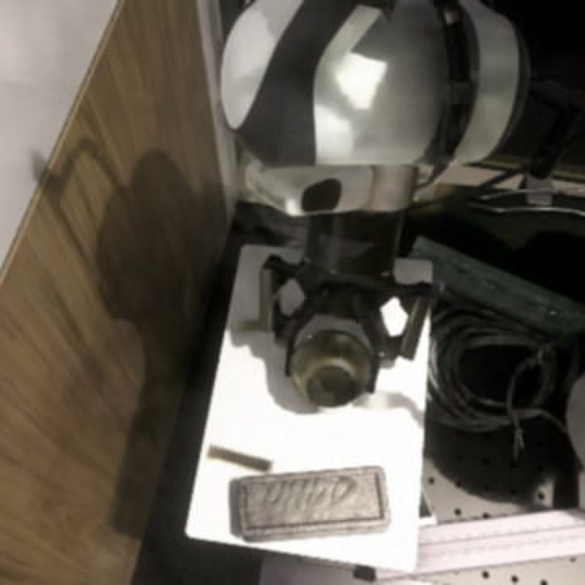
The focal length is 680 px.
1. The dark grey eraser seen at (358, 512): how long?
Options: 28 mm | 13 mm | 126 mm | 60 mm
126 mm
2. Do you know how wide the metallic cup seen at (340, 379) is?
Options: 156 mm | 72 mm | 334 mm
72 mm
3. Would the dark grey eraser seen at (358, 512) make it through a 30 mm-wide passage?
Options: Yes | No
No
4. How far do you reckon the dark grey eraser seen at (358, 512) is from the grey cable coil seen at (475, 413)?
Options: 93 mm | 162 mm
162 mm
